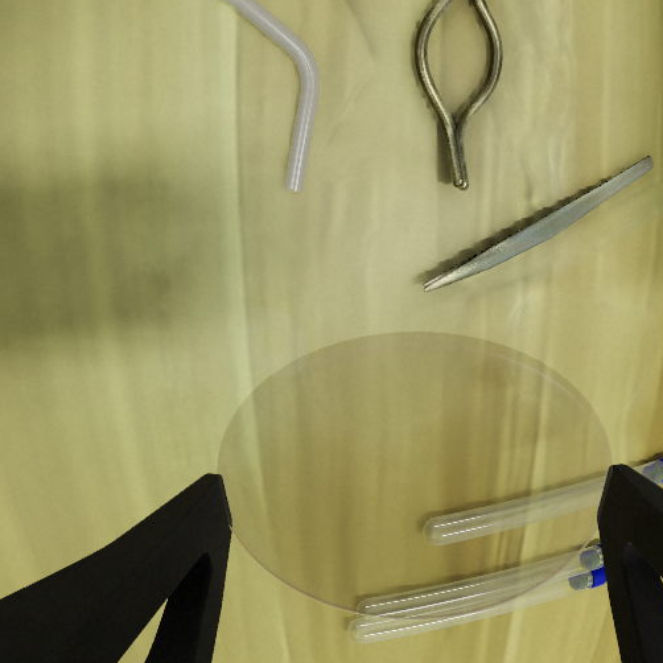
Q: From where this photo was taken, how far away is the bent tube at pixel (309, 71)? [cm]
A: Somewhere near 21.1 cm.
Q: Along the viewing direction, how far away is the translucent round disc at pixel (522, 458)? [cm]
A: Roughly 10.2 cm from the viewpoint.
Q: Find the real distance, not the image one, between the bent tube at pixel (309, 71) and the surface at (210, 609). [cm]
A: About 18.1 cm apart.
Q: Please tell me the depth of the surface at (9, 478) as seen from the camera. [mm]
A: It's about 250 mm away.
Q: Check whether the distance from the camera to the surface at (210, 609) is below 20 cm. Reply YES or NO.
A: YES
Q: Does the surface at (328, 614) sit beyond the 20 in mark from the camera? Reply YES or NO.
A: NO
